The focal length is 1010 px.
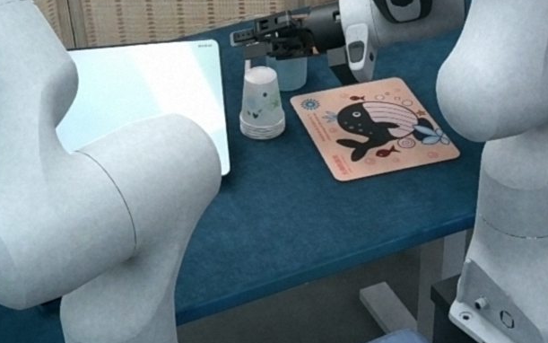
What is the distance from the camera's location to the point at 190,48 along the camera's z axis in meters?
1.55

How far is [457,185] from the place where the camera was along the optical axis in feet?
4.92

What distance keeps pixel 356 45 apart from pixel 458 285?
382mm

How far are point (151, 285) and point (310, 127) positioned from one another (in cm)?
72.9

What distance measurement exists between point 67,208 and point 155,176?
8.7cm

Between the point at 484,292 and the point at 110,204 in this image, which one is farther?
the point at 484,292

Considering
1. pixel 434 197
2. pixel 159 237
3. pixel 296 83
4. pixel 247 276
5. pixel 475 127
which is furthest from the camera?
pixel 296 83

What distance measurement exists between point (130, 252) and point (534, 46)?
0.45 m

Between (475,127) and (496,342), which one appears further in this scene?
(496,342)

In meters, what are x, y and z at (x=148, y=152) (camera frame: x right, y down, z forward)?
(-0.113, -0.017, 0.902)

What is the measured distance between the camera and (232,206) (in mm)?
1478

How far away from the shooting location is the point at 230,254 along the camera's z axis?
4.572 ft

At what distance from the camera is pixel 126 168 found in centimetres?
88.7

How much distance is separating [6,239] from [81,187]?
7.7cm

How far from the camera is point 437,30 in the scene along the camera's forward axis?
144.2cm

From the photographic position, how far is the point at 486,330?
1.22 metres

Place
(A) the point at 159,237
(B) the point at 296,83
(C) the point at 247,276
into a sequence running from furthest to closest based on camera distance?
1. (B) the point at 296,83
2. (C) the point at 247,276
3. (A) the point at 159,237

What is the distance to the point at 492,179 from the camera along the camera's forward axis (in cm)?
114.2

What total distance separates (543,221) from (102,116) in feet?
2.25

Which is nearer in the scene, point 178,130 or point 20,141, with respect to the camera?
point 20,141

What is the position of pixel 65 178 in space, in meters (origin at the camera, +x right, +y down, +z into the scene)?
(-0.178, 0.006, 0.862)

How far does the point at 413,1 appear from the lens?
137.2 cm

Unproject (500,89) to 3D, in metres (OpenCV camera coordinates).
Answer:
(0.225, -0.082, 1.001)
